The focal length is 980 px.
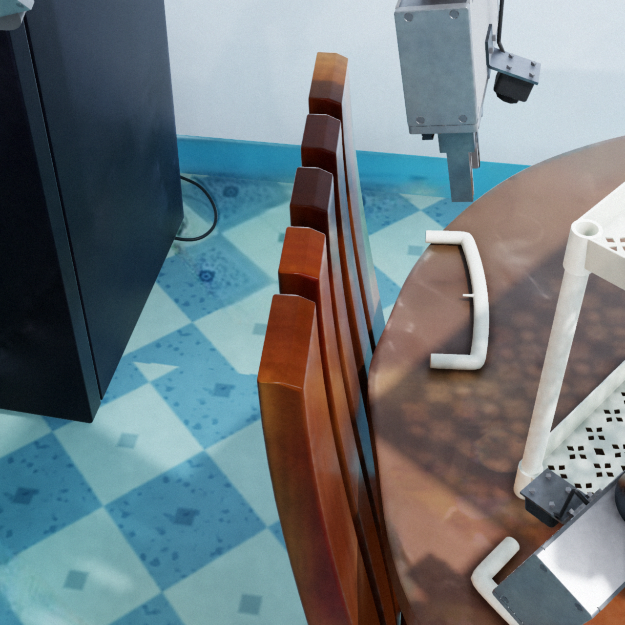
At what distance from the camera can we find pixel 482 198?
1.093 meters

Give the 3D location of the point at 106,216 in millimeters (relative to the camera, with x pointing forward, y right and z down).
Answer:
(1807, -379, -177)

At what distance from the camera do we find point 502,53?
665mm

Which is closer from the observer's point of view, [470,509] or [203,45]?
[470,509]

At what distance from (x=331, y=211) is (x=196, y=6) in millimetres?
1575

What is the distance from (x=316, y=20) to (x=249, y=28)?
0.505ft

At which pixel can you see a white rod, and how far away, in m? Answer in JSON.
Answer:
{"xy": [548, 384], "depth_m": 0.710}

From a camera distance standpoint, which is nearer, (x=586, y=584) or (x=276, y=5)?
(x=586, y=584)

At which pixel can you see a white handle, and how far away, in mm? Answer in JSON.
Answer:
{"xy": [482, 335], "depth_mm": 924}

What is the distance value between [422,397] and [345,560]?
179mm

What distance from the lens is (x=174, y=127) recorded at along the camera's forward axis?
2.157 metres

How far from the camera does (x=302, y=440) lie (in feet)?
2.061

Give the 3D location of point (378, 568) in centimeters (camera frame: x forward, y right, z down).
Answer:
(94.7, 6.4, 24.7)

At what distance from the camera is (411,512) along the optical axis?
2.620ft

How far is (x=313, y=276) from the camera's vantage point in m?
0.670

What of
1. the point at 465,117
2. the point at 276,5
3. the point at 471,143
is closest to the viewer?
the point at 465,117

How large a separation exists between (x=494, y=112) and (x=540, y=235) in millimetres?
1262

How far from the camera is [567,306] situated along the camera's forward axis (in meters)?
0.655

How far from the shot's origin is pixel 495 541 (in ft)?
2.552
